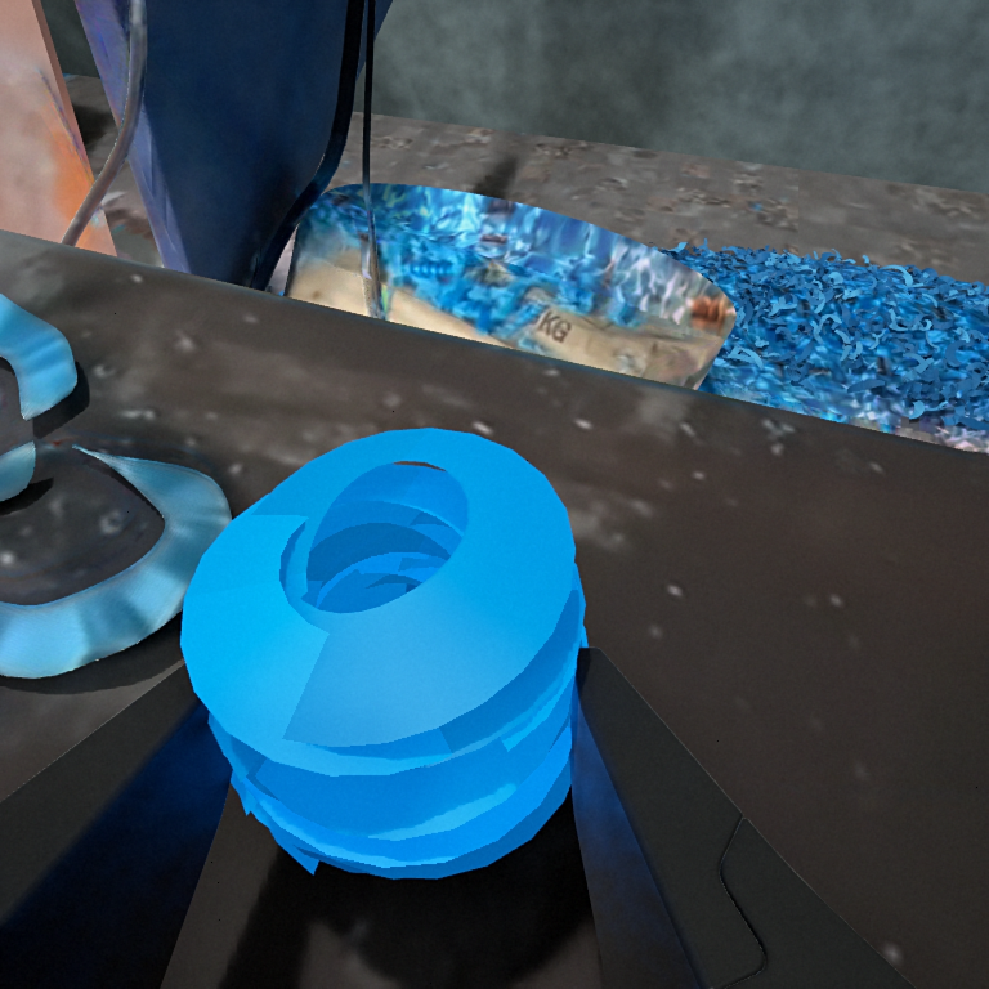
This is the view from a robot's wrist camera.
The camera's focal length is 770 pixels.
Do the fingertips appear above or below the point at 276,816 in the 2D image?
The fingertips appear above the point at 276,816 in the 2D image.

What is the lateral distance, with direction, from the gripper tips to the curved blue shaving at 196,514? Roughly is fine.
Probably 5 centimetres to the left.

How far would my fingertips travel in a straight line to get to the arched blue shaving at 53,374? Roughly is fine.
Looks like 14 centimetres.

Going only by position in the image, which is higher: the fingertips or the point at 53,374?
In the image, the point at 53,374 appears higher than the fingertips.

